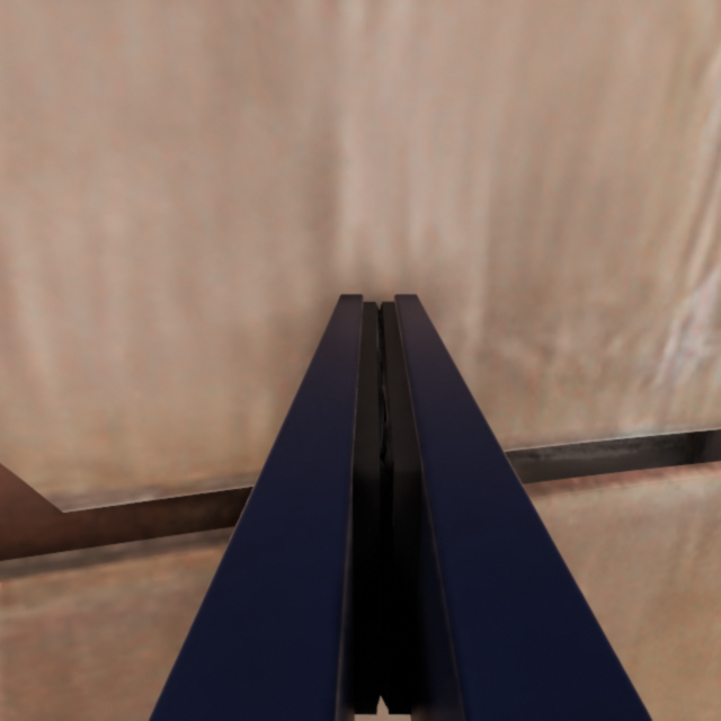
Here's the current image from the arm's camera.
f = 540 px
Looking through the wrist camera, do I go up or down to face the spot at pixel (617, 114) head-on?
up
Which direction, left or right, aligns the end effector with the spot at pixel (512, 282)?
right
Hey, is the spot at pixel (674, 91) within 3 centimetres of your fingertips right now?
No
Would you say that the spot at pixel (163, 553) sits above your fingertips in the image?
No
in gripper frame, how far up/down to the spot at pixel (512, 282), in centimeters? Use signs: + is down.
-1.3
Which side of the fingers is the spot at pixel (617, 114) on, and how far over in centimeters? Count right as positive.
+3.9
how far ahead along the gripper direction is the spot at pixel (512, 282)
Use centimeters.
1.1
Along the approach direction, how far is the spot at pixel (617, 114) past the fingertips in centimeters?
1.4
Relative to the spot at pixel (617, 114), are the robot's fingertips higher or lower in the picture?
Lower
